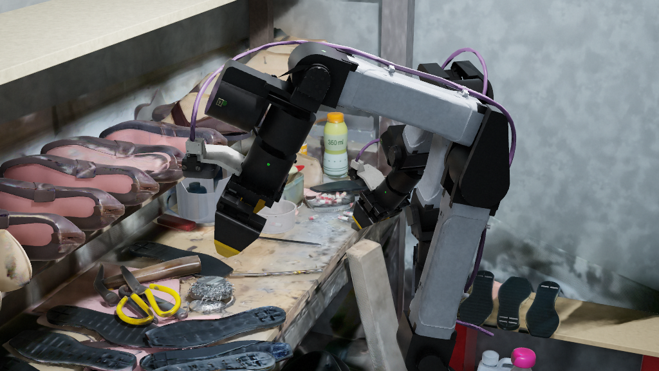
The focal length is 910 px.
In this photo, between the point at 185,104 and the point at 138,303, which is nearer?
the point at 138,303

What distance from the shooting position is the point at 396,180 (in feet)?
5.926

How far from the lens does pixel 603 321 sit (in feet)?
6.843

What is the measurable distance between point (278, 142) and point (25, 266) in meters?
0.342

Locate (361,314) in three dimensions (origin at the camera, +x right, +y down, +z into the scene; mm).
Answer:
(68, 268, 1889)

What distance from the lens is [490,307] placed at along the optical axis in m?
2.134

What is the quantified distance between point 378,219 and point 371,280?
0.124 metres

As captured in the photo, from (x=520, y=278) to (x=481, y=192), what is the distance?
46.17 inches

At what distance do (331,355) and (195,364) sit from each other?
0.853m

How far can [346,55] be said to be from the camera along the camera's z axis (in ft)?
3.631

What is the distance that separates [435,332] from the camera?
1.214m

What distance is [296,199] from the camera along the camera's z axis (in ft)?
6.587

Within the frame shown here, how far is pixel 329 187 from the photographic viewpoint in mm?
2075

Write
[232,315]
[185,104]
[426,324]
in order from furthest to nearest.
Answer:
[185,104] → [232,315] → [426,324]

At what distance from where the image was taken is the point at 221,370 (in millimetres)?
1396

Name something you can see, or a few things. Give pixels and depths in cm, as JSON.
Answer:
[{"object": "small red block", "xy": [181, 224], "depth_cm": 191.7}, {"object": "bottle", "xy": [520, 360], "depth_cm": 185.3}, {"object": "dark shoe sole", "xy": [520, 293], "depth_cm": 219.0}]

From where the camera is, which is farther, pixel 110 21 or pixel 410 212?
pixel 410 212

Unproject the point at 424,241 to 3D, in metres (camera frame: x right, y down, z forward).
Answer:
(0.176, 0.105, 1.688)
